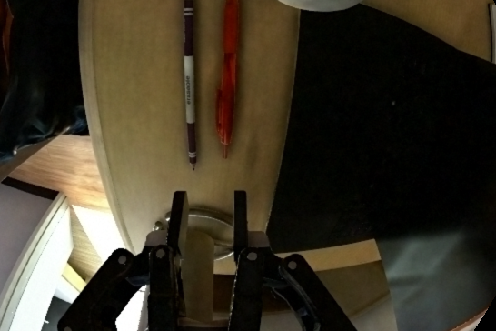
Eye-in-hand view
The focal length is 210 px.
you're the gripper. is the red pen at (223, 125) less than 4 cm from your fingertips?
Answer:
no
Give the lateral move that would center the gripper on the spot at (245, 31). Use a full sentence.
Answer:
The side-to-side move that centers the gripper on the spot at (245, 31) is 2.7 cm to the right.
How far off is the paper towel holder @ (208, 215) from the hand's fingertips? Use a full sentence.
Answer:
The distance from the fingertips to the paper towel holder @ (208, 215) is 13.6 cm.
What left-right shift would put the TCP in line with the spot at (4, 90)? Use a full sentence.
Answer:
The arm's lateral step to align the jaws with the spot at (4, 90) is 29.5 cm to the left.
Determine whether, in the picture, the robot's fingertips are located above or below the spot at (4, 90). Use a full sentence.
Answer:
The robot's fingertips appear below the spot at (4, 90) in the picture.
